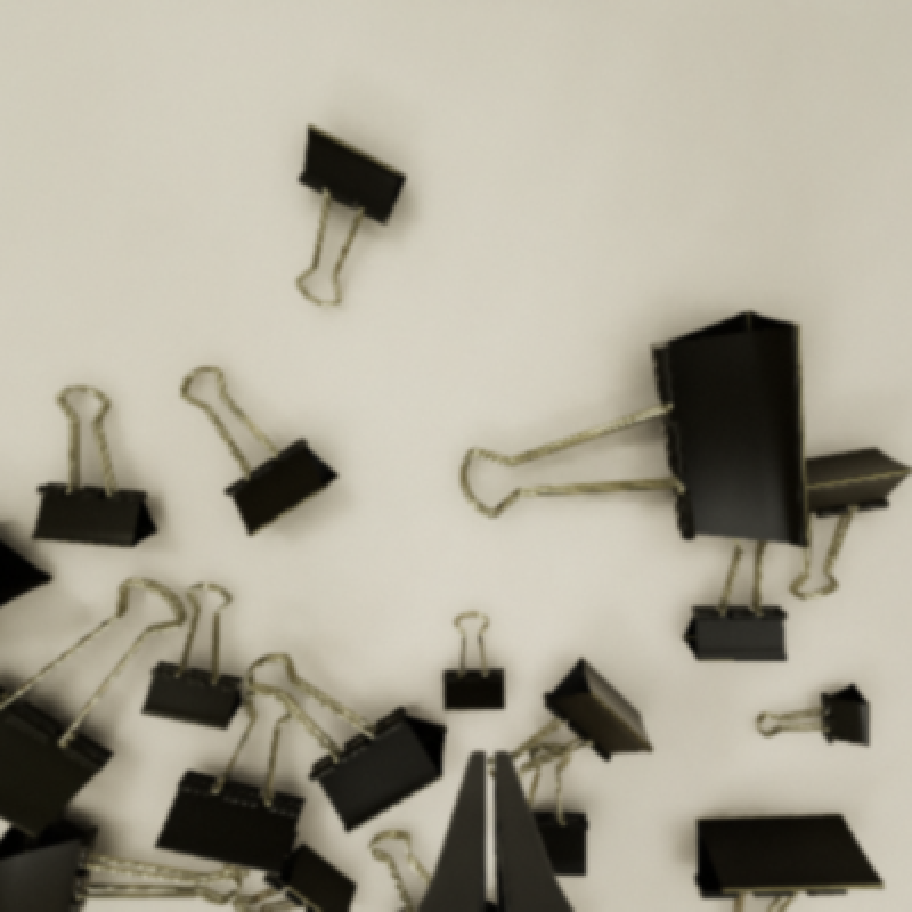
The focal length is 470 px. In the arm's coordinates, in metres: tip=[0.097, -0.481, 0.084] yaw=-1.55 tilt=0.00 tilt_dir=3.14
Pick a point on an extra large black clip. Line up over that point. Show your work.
Extra large black clip: at (751, 466)
Where the gripper would land: (487, 640)
Error right in the image ≈ 0.059 m
Error up in the image ≈ 0.067 m
Image right, in the arm's axes = (cos(yaw), sin(yaw)) = (cos(-1.55), sin(-1.55)) = (0.021, -1.000)
Image up, in the arm's axes = (-sin(yaw), cos(yaw)) = (1.000, 0.021)
Move = error right * image right + error up * image up = 0.059 * (0.021, -1.000) + 0.067 * (1.000, 0.021) = (0.068, -0.058) m
New position = tip + move = (0.097, -0.481) + (0.068, -0.058) = (0.165, -0.539) m
Distance to move = sqrt(0.068^2 + (-0.058)^2) = 0.089 m
Lined up to begin with (within 0.02 m)? 0.089 >= 0.02, so no
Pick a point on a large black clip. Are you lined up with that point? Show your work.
Large black clip: at (381, 787)
Where the gripper would land: (487, 640)
Error right in the image ≈ -0.034 m
Error up in the image ≈ -0.044 m
Image right, in the arm's axes = (cos(yaw), sin(yaw)) = (cos(-1.55), sin(-1.55)) = (0.021, -1.000)
Image up, in the arm's axes = (-sin(yaw), cos(yaw)) = (1.000, 0.021)
Move = error right * image right + error up * image up = -0.034 * (0.021, -1.000) + (-0.044) * (1.000, 0.021) = (-0.045, 0.033) m
New position = tip + move = (0.097, -0.481) + (-0.045, 0.033) = (0.052, -0.448) m
Distance to move = sqrt((-0.045)^2 + 0.033^2) = 0.056 m
Lined up (within 0.02 m)? 0.056 >= 0.02, so no
